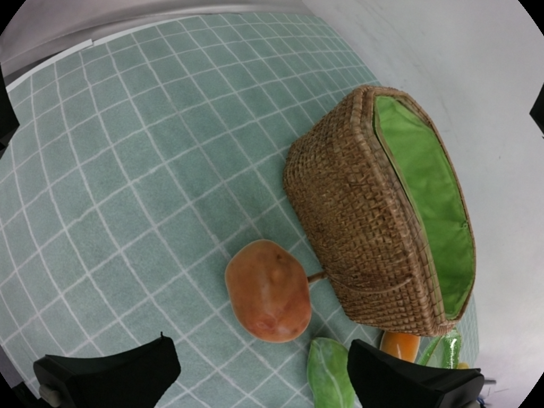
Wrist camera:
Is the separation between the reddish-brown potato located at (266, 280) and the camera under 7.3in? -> yes
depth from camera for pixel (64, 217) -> It's roughly 5.4in from the lens.
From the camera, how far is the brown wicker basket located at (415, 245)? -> Close to 5.5in.
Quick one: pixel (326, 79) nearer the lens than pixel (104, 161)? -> no
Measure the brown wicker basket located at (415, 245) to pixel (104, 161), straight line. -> roughly 11.0in
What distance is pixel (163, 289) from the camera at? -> 6.5in or so.
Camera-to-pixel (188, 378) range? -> Depth: 5.9in.
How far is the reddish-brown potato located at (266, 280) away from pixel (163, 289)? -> Roughly 3.7in.
